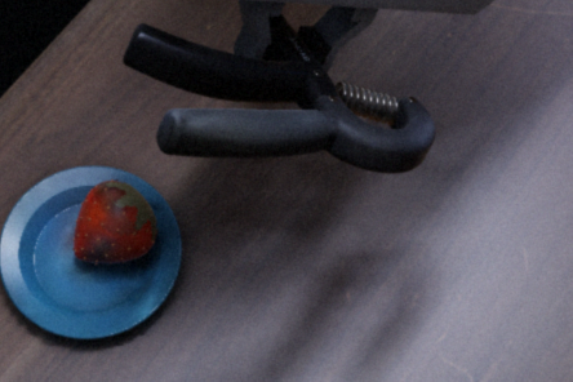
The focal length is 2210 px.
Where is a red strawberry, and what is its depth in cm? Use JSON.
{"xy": [101, 232], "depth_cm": 116.5}
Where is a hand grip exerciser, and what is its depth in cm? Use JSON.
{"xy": [251, 134], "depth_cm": 101.0}
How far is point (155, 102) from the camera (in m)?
1.240
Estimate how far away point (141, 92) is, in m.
1.243
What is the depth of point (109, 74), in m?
1.250
